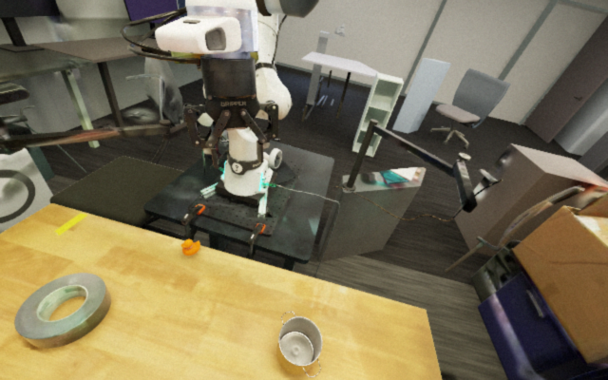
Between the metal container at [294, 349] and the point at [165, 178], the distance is one hundred eighteen centimetres.
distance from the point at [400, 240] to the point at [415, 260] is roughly twenty centimetres
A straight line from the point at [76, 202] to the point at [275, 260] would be one hundred eight centimetres long.
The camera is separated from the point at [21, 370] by forty-four centimetres.
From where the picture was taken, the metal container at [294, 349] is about fifty-five centimetres away.
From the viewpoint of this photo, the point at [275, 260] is one hundred sixty centimetres away.
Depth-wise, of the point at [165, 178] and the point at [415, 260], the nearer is the point at [165, 178].
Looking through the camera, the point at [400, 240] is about one hundred ninety-eight centimetres away.
